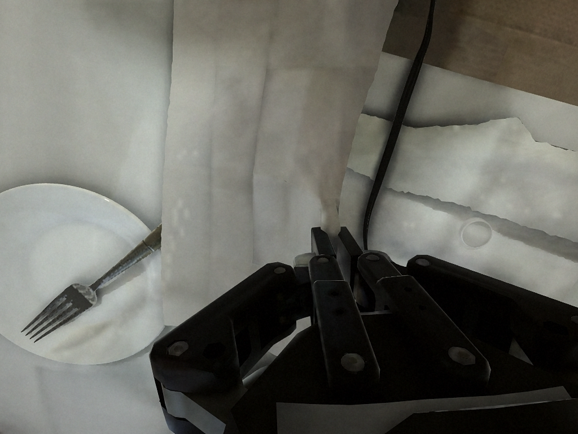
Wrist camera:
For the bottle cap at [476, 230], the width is 0.026 m.
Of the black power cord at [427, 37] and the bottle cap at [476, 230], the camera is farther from the bottle cap.
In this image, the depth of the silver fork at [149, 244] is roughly 0.248 m.
